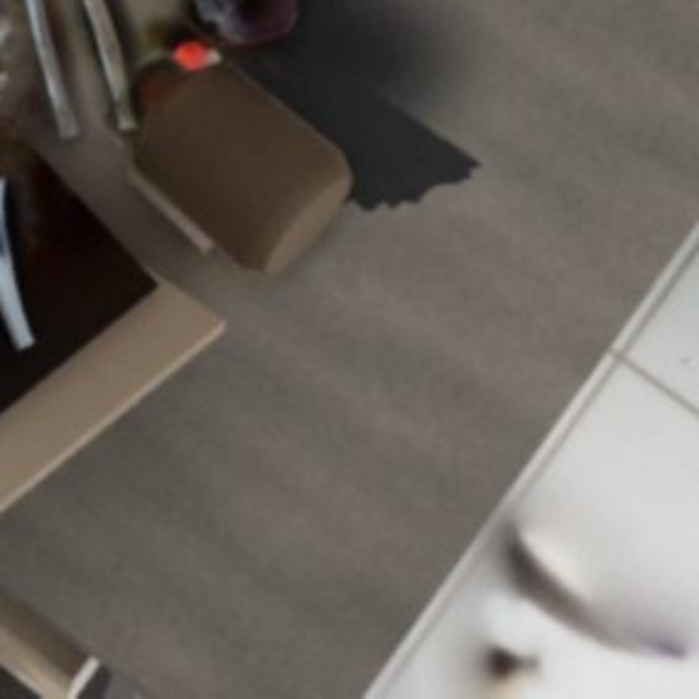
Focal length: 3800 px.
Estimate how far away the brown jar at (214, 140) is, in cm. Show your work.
True size ~ 11.4 cm
Edges: (138, 71), (318, 235)
Size in pixels = sqrt((318 - 138)**2 + (235 - 71)**2) = 244 px
Distance = focal length * true size / size in pixels = 3800 * 11.4 / 244 = 177.5 cm
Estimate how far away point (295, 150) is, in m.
1.763
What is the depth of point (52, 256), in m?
1.760
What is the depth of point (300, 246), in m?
1.800
